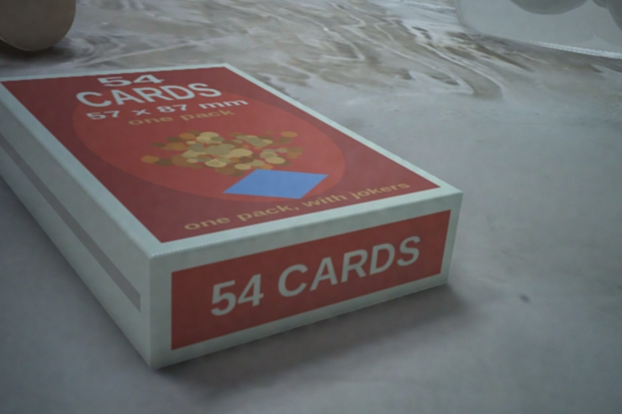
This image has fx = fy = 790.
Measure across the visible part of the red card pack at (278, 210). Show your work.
Physical size ≈ 7.6 cm
Opposite edges: (40, 225), (462, 199)
Size in pixels = √((462 - 40)² + (225 - 199)²) = 423 px
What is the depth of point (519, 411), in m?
0.12
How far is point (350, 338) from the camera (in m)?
0.13
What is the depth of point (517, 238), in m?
0.17
